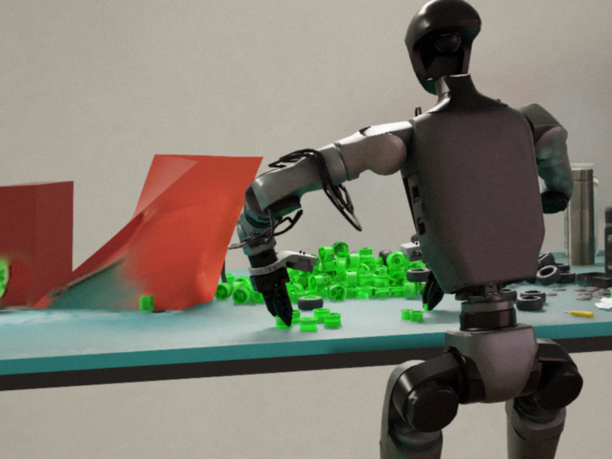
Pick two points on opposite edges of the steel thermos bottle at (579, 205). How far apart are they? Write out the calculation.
Actual span ~ 22.5 cm
Opposite edges: (579, 168), (581, 265)
Apparent span = sqrt((581 - 579)**2 + (265 - 168)**2) = 97 px
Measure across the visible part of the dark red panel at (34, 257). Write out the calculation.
Actual span ~ 25.3 cm
Opposite edges: (34, 182), (34, 305)
Apparent span = 305 - 182 = 123 px
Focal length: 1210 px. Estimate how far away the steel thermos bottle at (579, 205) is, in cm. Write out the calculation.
Depth = focal length * actual span / apparent span = 1210 * 22.5 / 97 = 280.7 cm
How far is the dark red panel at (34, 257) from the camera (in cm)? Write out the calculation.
Depth = focal length * actual span / apparent span = 1210 * 25.3 / 123 = 248.9 cm
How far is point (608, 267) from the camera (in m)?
2.57
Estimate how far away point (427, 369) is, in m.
1.93
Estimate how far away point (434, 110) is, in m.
1.93
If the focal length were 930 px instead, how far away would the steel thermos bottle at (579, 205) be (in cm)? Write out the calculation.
Depth = focal length * actual span / apparent span = 930 * 22.5 / 97 = 215.7 cm
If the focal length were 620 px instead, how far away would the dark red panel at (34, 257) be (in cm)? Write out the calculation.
Depth = focal length * actual span / apparent span = 620 * 25.3 / 123 = 127.5 cm
